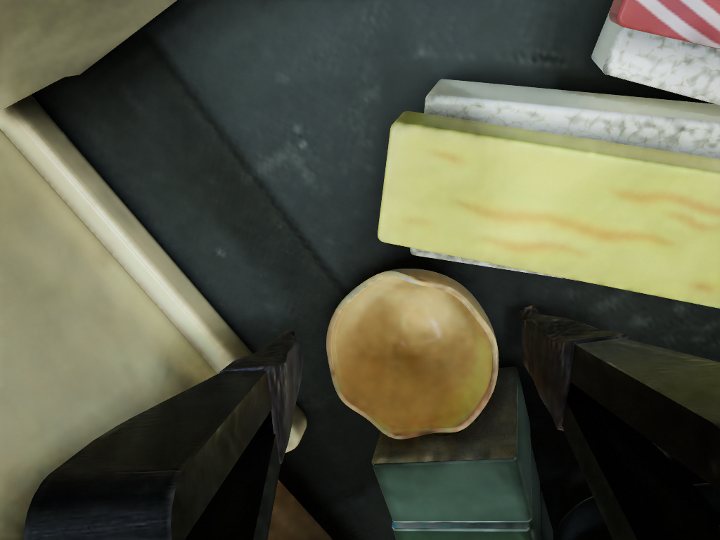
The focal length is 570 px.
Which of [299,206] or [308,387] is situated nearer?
[299,206]

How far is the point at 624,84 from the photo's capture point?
4.89 inches

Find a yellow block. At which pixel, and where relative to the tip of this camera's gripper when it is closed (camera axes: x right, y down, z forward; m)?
(654,196), offset (0.039, -0.029, -0.053)

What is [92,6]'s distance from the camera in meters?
0.110

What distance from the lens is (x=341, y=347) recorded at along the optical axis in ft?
0.498

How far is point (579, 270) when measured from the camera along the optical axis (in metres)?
0.110

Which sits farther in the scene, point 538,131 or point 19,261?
point 19,261

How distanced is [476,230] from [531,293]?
4.9cm

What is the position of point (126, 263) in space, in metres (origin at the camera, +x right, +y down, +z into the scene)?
(-0.069, -0.002, 0.167)

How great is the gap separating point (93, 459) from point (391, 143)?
0.239 feet

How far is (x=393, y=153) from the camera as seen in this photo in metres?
0.108

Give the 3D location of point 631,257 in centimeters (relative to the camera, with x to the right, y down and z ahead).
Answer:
(5.1, -0.2, 10.6)

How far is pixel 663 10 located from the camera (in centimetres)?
8.8

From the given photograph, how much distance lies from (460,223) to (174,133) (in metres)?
0.089

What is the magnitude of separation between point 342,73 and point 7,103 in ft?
0.272

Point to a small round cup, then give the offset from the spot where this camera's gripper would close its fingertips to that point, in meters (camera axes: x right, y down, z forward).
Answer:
[386, 373], offset (-0.005, 0.014, 0.007)

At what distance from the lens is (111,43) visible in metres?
0.140

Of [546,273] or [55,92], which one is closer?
[546,273]

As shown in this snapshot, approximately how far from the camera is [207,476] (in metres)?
0.087
